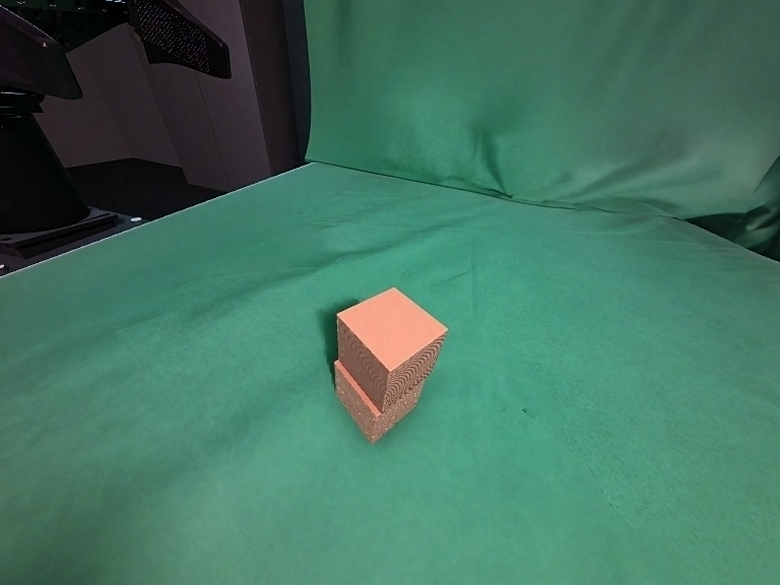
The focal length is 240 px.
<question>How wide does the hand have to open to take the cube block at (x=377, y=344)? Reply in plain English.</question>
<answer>That'd be about 41 millimeters.</answer>
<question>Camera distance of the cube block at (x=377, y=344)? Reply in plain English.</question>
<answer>About 81 millimeters from the camera.</answer>
